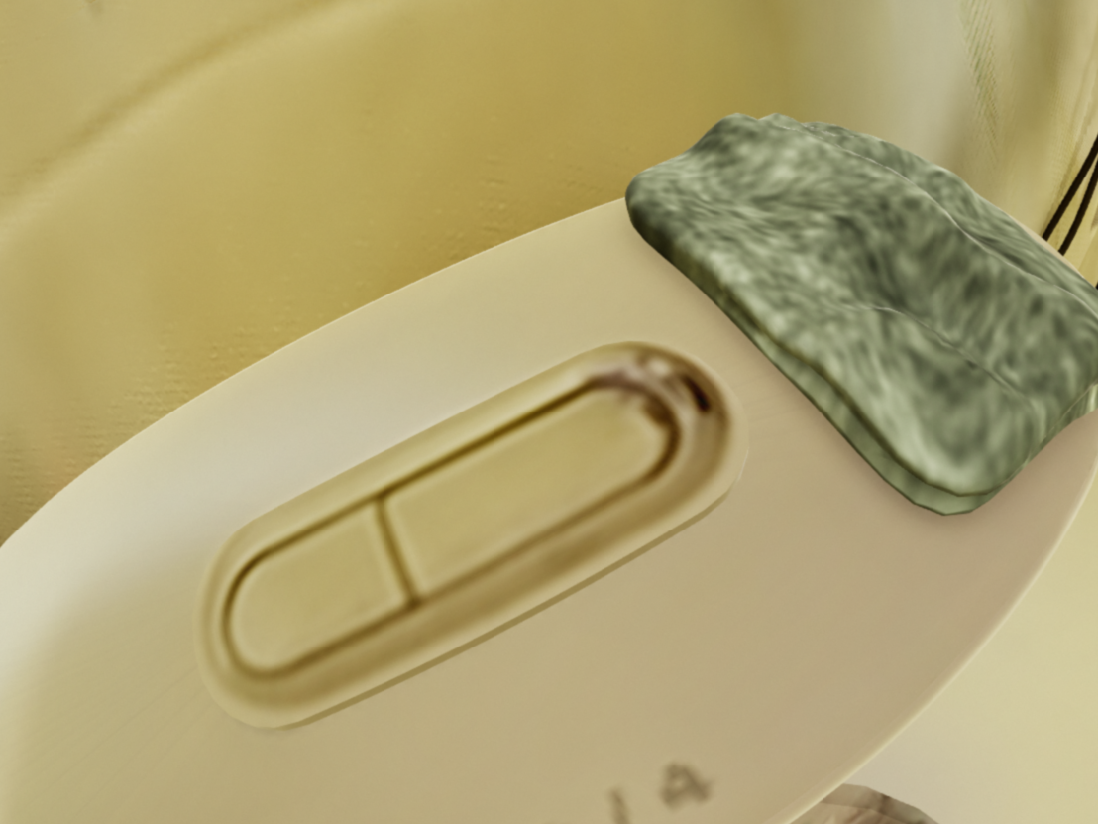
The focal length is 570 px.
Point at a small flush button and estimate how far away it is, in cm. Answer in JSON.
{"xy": [348, 576], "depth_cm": 8.9}
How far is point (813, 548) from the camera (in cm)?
9.0
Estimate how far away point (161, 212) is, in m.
0.182
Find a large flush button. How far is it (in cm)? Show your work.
Pixel: (552, 490)
Edges: (396, 549), (666, 410)
Apparent size = sqrt((666 - 396)**2 + (549 - 410)**2) = 304 px
Real size ~ 5.6 cm
Distance = focal length * real size / apparent size = 570 * 5.6 / 304 = 10.5 cm
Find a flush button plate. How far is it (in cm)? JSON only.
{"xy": [710, 439], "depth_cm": 10.2}
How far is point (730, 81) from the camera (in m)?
0.293
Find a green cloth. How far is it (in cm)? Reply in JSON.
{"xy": [891, 289], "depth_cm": 10.9}
